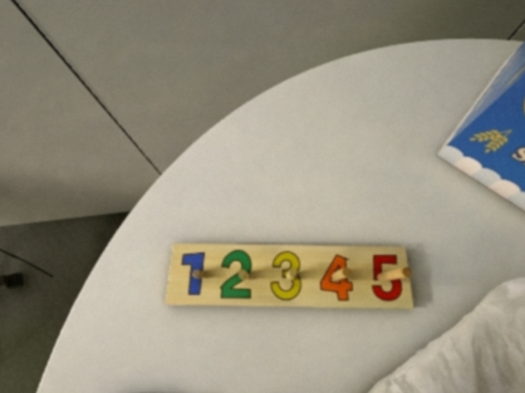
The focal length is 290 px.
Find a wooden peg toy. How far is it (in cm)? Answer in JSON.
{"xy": [212, 284], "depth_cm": 25.8}
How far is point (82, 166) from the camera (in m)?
0.966
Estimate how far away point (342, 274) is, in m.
0.224
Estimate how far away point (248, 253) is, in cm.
26.7
